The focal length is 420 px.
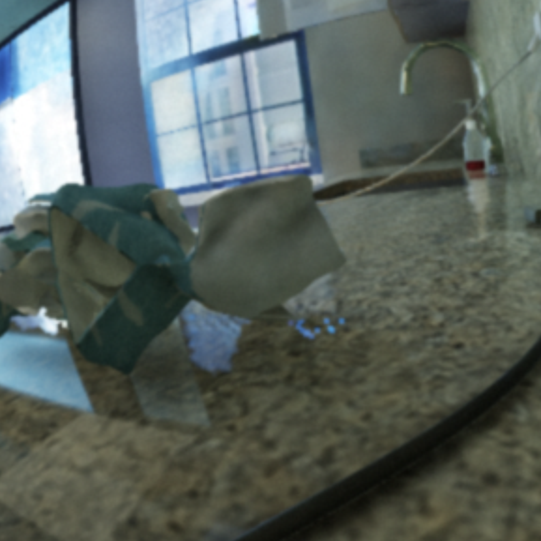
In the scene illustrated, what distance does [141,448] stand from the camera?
0.140 meters

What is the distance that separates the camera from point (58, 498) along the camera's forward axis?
11.4 centimetres

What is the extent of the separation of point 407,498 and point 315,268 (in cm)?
9.1

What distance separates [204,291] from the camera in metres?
0.156

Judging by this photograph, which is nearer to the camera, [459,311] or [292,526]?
[292,526]

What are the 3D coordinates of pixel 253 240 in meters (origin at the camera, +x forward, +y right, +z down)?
(0.158, -0.006, -0.011)

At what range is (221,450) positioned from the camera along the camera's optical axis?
0.436 feet

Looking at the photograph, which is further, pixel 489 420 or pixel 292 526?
pixel 489 420

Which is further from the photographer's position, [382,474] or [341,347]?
[341,347]

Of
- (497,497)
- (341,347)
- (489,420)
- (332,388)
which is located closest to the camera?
(497,497)

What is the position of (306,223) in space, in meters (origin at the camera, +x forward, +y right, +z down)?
(0.160, 0.014, -0.018)

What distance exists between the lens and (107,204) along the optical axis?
160 millimetres

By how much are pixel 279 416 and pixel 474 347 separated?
0.086m

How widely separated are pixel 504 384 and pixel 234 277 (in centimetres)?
10.3

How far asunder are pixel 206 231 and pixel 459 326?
0.123 m

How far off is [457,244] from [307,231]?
0.714ft

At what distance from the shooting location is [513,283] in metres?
0.216

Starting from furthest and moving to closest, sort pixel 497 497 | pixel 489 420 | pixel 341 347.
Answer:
pixel 341 347 → pixel 489 420 → pixel 497 497

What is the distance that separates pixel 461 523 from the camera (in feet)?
0.266

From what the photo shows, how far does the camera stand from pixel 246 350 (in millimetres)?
208

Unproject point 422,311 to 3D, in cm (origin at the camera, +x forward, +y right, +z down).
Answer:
(21.0, 7.9, 2.3)

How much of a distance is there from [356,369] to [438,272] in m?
0.130

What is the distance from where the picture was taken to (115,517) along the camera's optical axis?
105 millimetres
